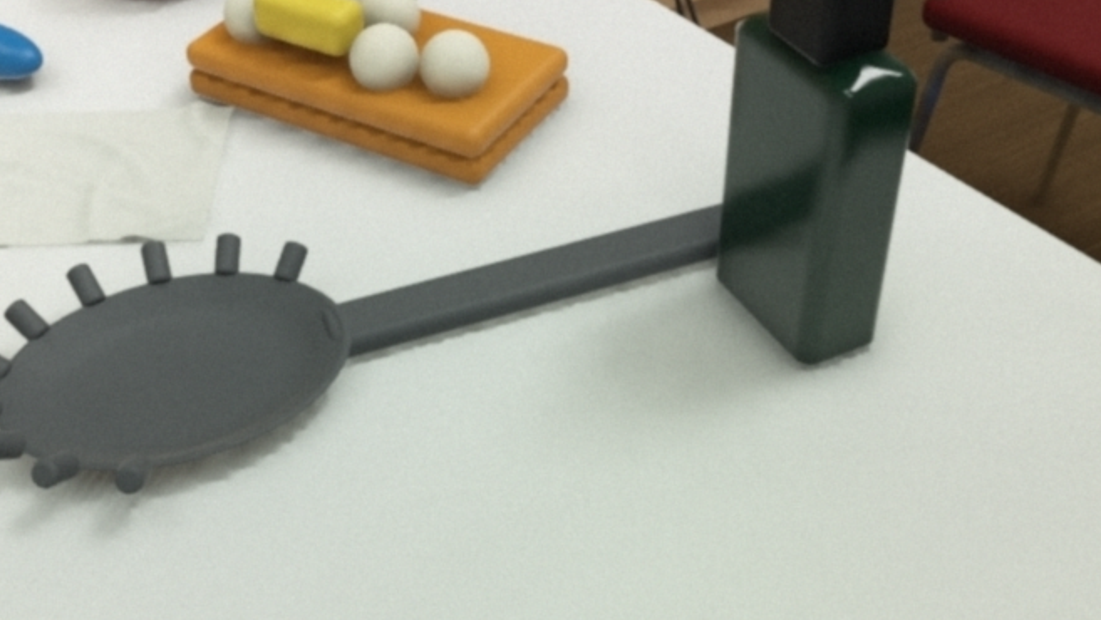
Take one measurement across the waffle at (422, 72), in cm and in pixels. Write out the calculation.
True span: about 15.6 cm
Opposite edges: (223, 6), (549, 115)
Span in pixels = sqrt((549 - 223)^2 + (115 - 6)^2) = 344 px
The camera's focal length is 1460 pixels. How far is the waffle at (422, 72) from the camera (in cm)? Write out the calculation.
Distance = focal length * true span / span in pixels = 1460 * 15.6 / 344 = 66.2 cm
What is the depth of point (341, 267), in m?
0.583
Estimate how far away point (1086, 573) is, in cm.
45.1
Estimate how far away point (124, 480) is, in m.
0.466
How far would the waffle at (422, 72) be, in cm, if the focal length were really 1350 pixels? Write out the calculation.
Distance = focal length * true span / span in pixels = 1350 * 15.6 / 344 = 61.2 cm
